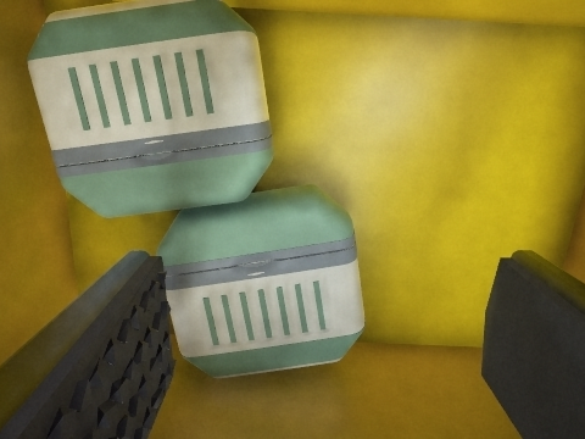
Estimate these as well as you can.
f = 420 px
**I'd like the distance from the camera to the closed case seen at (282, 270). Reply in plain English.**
9.4 cm or so.

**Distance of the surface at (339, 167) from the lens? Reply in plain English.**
Its depth is about 11.0 cm.

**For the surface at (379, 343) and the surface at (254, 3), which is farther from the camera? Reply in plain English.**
The surface at (379, 343), it's more distant.

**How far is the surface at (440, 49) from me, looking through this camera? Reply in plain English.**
Close to 10.1 cm.

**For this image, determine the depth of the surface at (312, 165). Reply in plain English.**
Close to 10.9 cm.

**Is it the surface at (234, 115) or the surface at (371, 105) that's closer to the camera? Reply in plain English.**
Pretty sure it's the surface at (234, 115).

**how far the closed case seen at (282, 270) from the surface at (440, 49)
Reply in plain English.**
Close to 6.5 cm.

